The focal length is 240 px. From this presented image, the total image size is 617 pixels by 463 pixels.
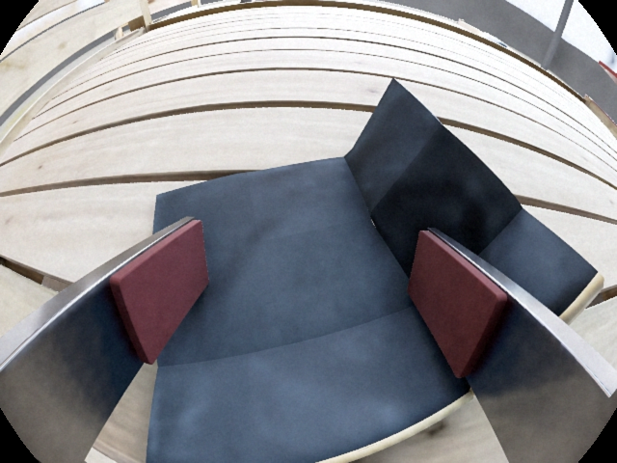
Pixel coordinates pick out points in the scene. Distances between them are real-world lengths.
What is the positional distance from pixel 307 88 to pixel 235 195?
0.11 metres

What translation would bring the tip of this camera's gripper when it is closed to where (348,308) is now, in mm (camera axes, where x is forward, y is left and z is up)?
(0, -13, -17)

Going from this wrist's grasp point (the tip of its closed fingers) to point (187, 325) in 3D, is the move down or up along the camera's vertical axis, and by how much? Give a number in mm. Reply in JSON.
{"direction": "down", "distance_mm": 24}

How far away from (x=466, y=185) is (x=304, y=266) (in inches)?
2.44

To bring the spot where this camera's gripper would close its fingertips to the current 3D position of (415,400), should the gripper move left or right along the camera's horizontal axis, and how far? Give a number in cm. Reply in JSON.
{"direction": "right", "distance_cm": 2.7}

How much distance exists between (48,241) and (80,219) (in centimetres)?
3.3

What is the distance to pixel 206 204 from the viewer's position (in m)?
0.10

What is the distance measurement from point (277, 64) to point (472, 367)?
9.97 inches

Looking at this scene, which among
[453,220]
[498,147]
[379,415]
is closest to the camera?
[379,415]

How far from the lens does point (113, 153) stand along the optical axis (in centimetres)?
13.0

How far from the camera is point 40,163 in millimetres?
136

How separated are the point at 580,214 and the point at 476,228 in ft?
0.62

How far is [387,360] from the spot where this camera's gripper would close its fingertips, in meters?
0.04

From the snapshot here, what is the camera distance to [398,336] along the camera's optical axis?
0.07m

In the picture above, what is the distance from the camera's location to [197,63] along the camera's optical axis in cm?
21.2

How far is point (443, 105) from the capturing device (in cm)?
16.2

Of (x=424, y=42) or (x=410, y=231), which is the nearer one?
(x=410, y=231)

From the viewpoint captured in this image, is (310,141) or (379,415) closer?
(379,415)

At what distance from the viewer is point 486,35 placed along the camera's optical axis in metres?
0.73

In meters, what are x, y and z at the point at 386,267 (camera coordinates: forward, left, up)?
(0.086, -0.028, -0.013)

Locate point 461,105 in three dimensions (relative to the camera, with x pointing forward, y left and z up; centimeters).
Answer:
(16.6, -13.5, 11.1)

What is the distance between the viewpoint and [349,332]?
0.07 metres

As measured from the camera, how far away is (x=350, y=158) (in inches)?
4.50

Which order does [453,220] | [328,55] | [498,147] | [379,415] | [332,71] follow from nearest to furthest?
[379,415] → [453,220] → [498,147] → [332,71] → [328,55]

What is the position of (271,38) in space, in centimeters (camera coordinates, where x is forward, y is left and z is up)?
(26.6, 5.2, 27.1)

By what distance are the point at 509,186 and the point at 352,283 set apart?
12.6 cm

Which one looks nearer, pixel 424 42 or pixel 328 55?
pixel 328 55
